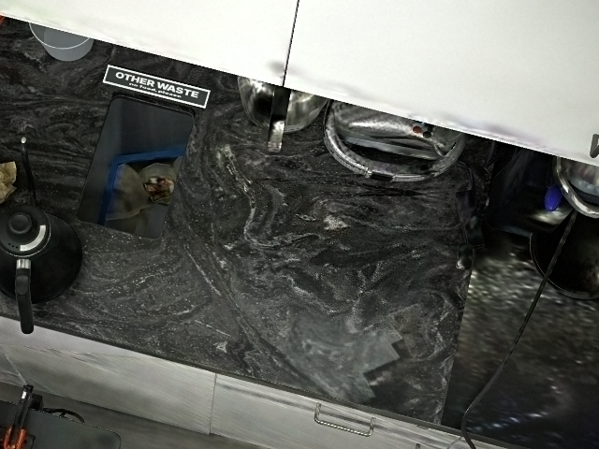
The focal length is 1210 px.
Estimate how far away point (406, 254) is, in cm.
199.7
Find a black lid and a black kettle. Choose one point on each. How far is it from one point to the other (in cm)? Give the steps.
Black lid: pixel (28, 223), depth ≈ 178.6 cm
Black kettle: pixel (52, 273), depth ≈ 188.3 cm
Difference in the image plane ≈ 8.1 cm
Depth difference = 188.3 - 178.6 = 9.7 cm
Total distance = √(difference in the image plane² + depth difference²) = √(8.1² + 9.7²) = 12.6 cm
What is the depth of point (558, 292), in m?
1.99
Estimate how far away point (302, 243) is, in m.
2.00
